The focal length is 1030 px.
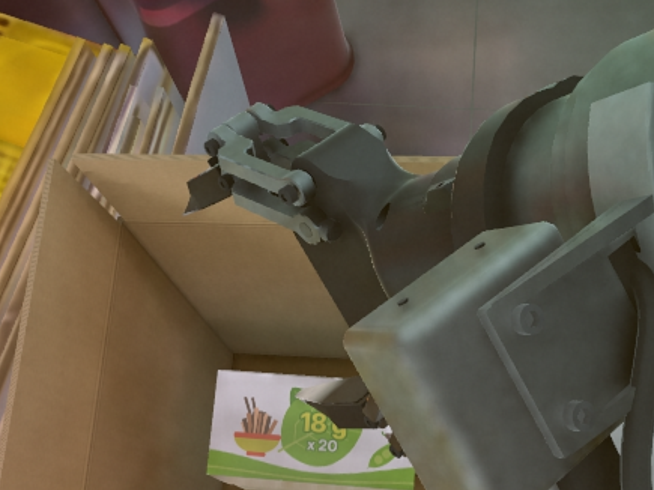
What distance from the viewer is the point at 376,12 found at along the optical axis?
139.8 centimetres

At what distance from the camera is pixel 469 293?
179 millimetres

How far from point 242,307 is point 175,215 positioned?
19.9cm

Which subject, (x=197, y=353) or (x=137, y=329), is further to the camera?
(x=197, y=353)

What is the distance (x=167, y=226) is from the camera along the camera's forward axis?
1.847ft

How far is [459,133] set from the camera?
1.339 meters

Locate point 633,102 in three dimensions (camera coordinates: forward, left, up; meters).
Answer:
(0.193, -0.057, 0.026)

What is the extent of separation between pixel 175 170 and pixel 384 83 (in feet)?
3.027

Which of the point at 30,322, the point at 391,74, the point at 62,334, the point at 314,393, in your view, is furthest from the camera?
the point at 391,74

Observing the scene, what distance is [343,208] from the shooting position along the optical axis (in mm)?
310

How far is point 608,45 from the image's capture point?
4.463 ft

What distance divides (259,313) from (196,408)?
0.086 meters

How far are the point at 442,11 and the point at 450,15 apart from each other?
12 mm

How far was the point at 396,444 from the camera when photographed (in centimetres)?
35.1

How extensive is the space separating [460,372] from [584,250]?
0.031 metres

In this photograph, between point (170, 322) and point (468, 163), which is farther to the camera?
point (170, 322)

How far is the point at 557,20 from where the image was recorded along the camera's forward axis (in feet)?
4.514

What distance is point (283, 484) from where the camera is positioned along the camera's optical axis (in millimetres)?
728

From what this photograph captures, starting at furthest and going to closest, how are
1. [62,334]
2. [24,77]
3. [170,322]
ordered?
[24,77] → [170,322] → [62,334]

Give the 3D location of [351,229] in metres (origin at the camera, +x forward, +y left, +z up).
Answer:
(0.313, -0.007, 0.005)

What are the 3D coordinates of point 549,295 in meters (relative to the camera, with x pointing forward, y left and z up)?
(0.182, -0.039, -0.009)

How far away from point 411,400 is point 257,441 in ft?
1.742

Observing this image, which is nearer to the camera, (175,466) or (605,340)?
(605,340)
